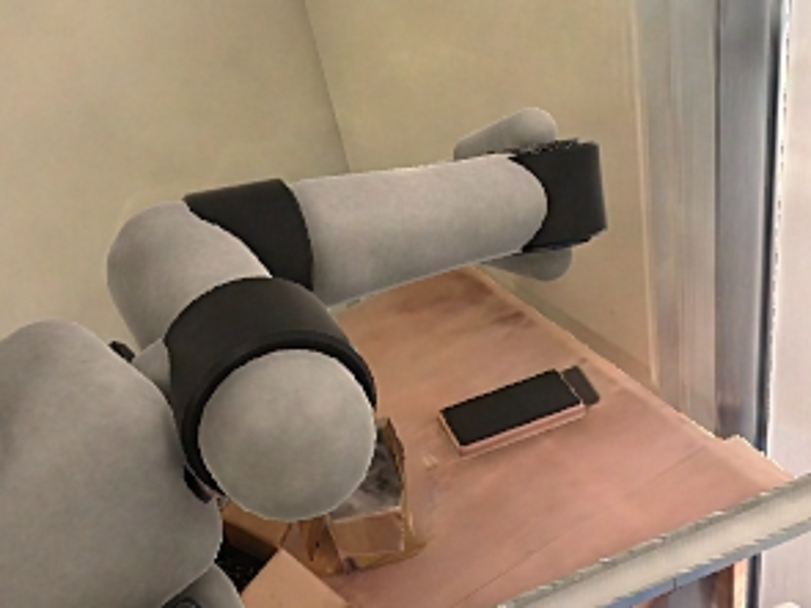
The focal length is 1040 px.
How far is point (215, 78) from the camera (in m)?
1.533
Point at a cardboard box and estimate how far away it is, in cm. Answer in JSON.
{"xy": [367, 546], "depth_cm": 106.1}
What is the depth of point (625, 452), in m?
1.161
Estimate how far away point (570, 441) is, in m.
1.191
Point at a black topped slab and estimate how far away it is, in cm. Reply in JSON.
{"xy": [490, 419], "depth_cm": 121.6}
